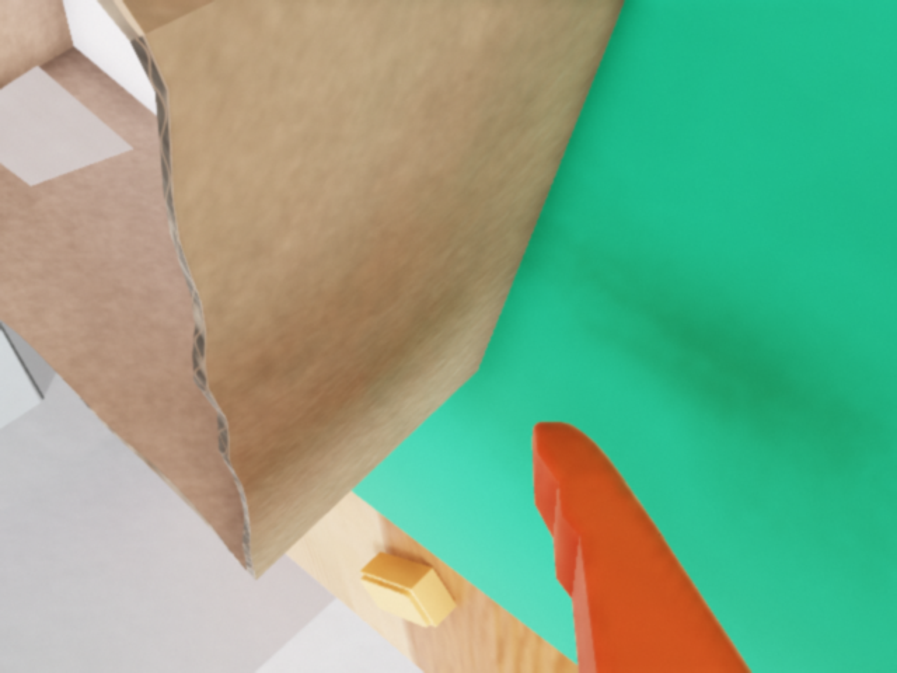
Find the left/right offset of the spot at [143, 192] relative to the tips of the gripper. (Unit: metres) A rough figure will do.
Left: 0.06 metres
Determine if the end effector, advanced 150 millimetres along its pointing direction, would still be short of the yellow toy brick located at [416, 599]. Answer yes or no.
No
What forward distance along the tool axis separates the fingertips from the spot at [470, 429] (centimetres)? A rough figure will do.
Approx. 5 centimetres
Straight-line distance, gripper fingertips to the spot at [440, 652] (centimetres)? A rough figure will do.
Approx. 23 centimetres
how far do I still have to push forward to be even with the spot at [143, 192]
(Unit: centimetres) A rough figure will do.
Approx. 8 centimetres
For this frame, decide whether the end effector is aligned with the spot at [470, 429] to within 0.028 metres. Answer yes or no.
No
